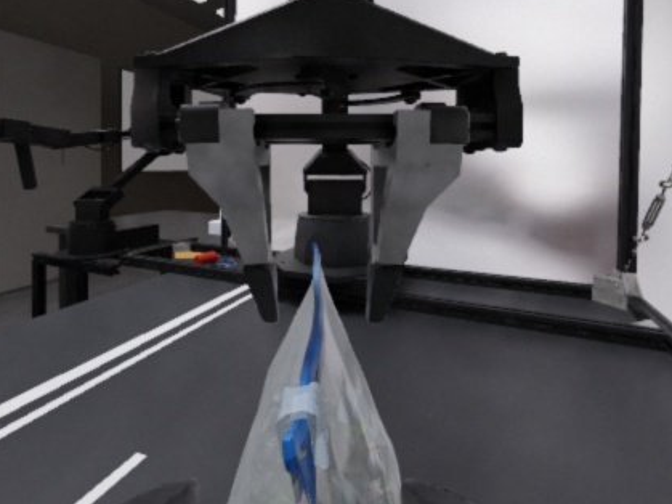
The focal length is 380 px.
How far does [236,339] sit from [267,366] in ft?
0.247

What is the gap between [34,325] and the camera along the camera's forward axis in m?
0.496

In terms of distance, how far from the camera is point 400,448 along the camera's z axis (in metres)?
0.318

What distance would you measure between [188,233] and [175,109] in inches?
47.95

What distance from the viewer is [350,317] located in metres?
0.552

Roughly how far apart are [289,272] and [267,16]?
463 millimetres

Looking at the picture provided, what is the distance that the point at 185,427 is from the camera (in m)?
0.328

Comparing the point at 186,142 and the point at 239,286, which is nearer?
the point at 186,142

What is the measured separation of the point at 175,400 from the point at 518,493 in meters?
0.268

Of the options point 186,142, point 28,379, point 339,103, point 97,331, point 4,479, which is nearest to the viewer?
point 186,142

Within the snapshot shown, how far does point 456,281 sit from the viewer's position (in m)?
0.707

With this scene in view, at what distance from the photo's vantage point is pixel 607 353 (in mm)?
473

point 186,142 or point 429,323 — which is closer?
point 186,142

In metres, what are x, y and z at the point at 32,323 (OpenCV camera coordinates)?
(-0.398, 0.082, 0.500)

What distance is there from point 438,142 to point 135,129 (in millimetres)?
114

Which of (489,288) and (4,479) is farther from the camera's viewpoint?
(489,288)

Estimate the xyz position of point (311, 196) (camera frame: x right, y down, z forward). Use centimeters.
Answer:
(-4.4, -10.2, 60.6)

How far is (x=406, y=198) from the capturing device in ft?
0.484

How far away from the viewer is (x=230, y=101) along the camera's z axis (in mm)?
790

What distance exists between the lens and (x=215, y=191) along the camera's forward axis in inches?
5.47

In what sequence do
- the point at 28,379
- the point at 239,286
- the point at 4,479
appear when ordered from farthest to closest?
1. the point at 239,286
2. the point at 28,379
3. the point at 4,479

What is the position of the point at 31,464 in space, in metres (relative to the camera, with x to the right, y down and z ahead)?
(-0.212, 0.137, 0.286)

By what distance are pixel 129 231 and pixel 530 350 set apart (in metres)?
0.828
